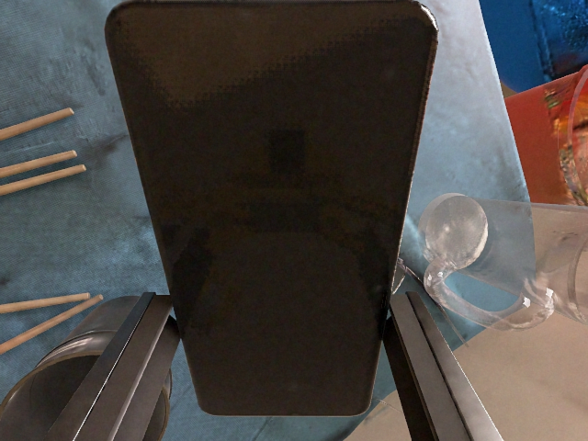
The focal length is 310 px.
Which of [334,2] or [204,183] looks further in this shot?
[204,183]

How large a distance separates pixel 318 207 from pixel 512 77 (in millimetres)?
800

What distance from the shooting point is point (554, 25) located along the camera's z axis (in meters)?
0.555

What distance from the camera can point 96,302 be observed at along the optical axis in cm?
24.8

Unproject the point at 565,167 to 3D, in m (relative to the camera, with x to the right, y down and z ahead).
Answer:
(0.432, -0.084, 0.492)

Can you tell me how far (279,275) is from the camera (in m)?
0.107

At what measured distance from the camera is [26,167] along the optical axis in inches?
8.78

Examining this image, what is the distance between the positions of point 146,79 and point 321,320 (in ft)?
0.313

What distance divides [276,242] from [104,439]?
0.067 metres

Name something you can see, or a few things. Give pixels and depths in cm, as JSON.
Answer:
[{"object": "wooden chopstick", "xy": [44, 119], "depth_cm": 22.2}, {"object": "clear mug", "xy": [552, 267], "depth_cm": 20.3}, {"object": "black smartphone", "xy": [265, 277], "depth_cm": 10.7}]

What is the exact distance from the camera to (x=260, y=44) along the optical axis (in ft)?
0.242

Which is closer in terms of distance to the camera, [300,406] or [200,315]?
[200,315]

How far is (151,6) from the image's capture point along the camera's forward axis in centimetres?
7.0

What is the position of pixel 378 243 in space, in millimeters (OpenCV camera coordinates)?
(27, 8, 101)

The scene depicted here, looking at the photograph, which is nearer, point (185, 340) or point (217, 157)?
point (217, 157)

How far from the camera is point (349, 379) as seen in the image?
5.26 inches

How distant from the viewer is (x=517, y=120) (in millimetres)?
566

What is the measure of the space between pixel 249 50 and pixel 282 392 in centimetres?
13.4
